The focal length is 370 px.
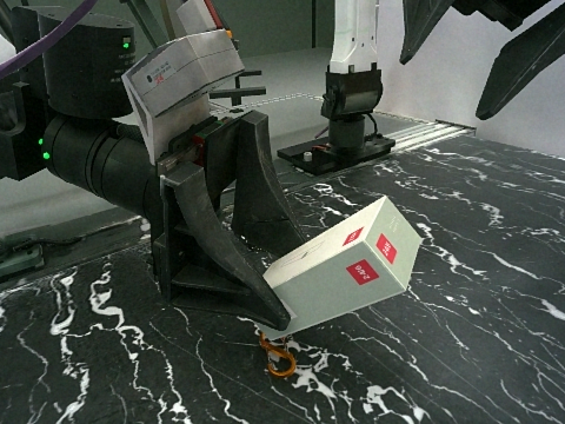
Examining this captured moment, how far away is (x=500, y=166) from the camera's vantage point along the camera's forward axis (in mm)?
636

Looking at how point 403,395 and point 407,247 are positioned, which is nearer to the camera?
point 407,247

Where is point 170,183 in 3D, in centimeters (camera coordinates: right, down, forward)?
(-5.6, -1.4, 18.1)

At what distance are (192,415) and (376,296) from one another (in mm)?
167

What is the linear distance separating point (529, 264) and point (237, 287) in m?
0.34

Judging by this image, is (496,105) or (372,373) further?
(372,373)

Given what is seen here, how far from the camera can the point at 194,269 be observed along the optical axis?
0.775ft

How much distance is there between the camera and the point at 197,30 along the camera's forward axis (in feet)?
0.66

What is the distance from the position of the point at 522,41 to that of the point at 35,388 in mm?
453

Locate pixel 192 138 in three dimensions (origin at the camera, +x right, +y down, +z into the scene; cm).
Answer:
(-5.5, -4.5, 22.4)

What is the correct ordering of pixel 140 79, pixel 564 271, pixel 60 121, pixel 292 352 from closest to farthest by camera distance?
pixel 140 79 < pixel 60 121 < pixel 292 352 < pixel 564 271

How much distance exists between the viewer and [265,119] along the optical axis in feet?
0.84

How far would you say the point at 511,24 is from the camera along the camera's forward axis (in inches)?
11.74

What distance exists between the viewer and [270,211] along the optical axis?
0.28m

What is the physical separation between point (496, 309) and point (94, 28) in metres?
0.39

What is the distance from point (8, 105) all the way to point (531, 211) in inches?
22.81

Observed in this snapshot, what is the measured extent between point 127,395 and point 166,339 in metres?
0.06

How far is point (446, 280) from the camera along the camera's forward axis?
38.9 centimetres

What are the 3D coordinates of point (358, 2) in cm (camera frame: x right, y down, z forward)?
(10.8, -30.2, 54.8)

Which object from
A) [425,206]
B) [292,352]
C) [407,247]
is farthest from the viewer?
[425,206]

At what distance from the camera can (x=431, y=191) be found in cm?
56.7

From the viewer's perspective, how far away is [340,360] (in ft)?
1.00
